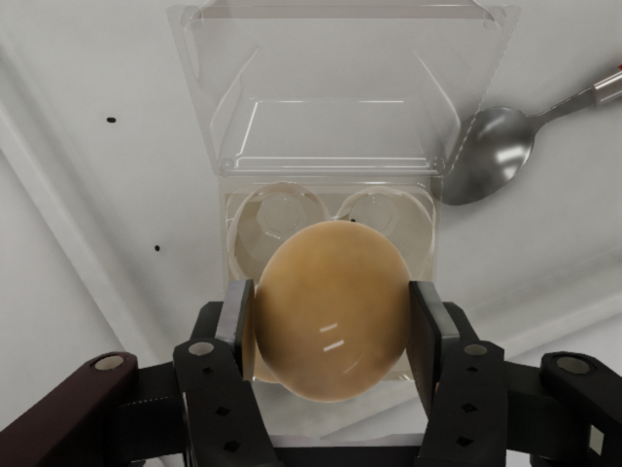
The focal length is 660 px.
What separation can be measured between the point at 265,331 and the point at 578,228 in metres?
0.238

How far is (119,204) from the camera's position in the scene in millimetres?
343

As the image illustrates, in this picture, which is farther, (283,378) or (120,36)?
(120,36)

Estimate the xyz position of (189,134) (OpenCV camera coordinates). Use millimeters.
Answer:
(-61, -49, 332)

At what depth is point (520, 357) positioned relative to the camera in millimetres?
379

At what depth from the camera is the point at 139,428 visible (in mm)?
133

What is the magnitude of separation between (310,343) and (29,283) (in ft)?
0.839

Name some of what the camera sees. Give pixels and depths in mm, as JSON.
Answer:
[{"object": "egg", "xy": [316, 278], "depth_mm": 166}]

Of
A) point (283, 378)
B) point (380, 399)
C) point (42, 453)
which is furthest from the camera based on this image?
point (380, 399)

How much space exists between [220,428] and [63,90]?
26.2cm

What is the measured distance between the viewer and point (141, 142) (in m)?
0.333

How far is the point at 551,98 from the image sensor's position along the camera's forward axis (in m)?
0.327

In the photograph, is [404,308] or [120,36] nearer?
[404,308]

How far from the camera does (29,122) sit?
31.7 cm

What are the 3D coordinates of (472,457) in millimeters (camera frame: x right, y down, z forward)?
(24, 34, 100)

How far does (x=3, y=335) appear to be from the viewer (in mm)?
373

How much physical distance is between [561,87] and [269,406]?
22.9 cm

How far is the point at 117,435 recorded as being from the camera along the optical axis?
13.1 cm
